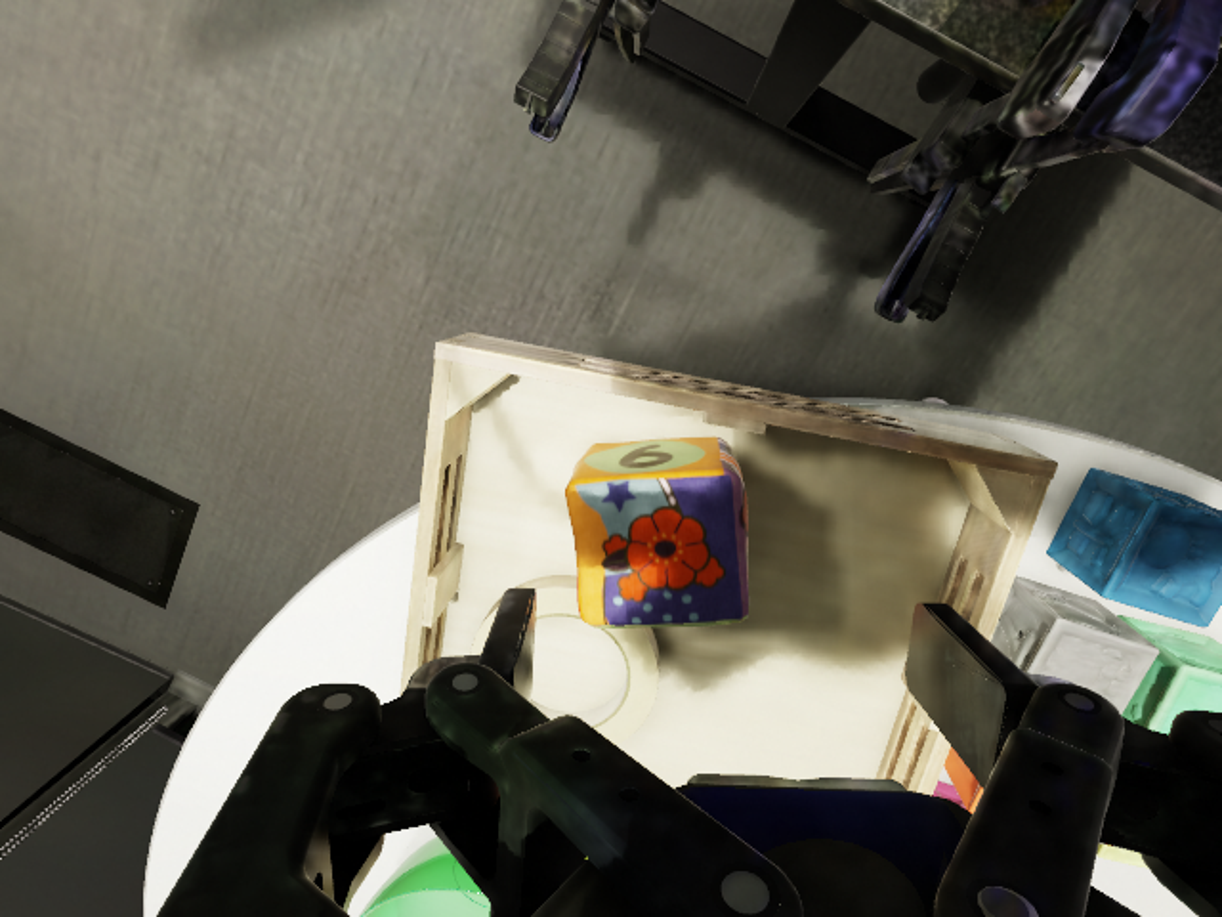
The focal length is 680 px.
[request] Measured side to side, is the colourful cube seen at (646, 537) larger than 6 cm? Reply YES or NO.
[reply] YES.
[request] Not the pixel distance, the real one: how far is the colourful cube seen at (646, 537) from the blue building block seen at (1169, 566), in cm?
[reply] Around 25.2 cm.
